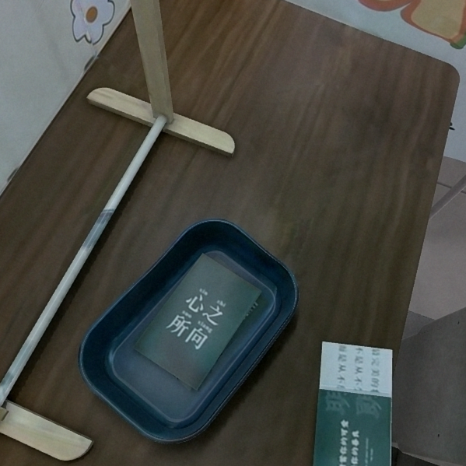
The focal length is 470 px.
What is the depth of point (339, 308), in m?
0.627
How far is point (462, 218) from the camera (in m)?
1.562
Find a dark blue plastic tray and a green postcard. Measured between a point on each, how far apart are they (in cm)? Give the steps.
Dark blue plastic tray: at (161, 398), depth ≈ 55.3 cm
Green postcard: at (258, 303), depth ≈ 60.8 cm
Difference across the image ≈ 15.4 cm
Depth difference = 60.8 - 55.3 = 5.5 cm
Total distance = √(difference across the image² + depth difference²) = √(15.4² + 5.5²) = 16.4 cm
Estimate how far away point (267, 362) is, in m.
0.589
